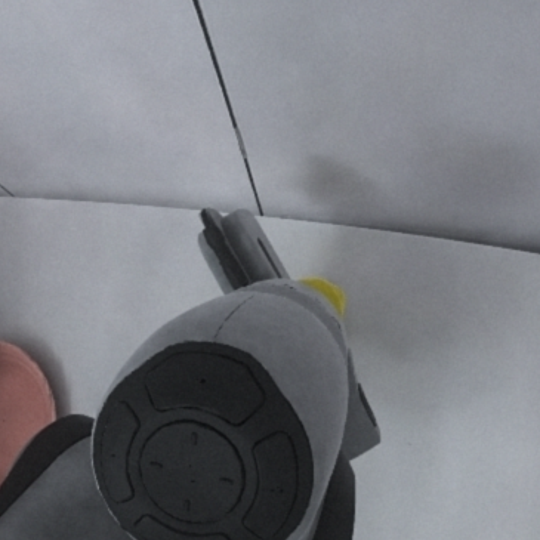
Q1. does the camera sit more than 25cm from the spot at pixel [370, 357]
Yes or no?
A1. Yes.

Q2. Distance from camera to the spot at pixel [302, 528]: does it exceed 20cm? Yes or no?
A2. No.

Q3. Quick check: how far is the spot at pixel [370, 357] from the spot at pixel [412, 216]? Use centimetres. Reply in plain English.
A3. Around 16.7cm, point to point.

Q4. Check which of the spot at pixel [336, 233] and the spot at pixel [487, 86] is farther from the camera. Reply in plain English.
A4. The spot at pixel [336, 233] is further.

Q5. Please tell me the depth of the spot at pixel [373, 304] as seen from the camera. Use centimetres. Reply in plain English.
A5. Estimated at 48.6cm.

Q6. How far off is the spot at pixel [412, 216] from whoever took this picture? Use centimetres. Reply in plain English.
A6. 49.2cm or so.

